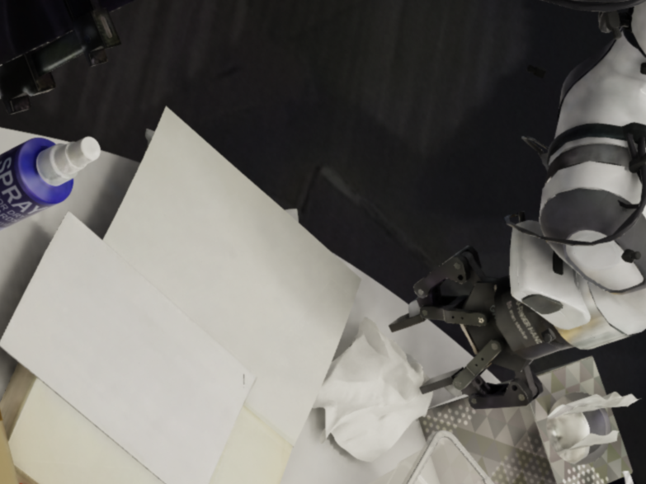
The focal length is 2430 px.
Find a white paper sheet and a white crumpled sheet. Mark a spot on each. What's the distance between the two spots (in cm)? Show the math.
White paper sheet: at (121, 345), depth ≈ 190.3 cm
White crumpled sheet: at (353, 401), depth ≈ 209.8 cm
Difference in the image plane ≈ 18.4 cm
Depth difference = 209.8 - 190.3 = 19.5 cm
Straight-line distance = √(difference in the image plane² + depth difference²) = √(18.4² + 19.5²) = 26.8 cm
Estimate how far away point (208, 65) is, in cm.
319.7
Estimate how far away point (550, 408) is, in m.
2.136
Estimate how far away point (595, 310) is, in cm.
191.4
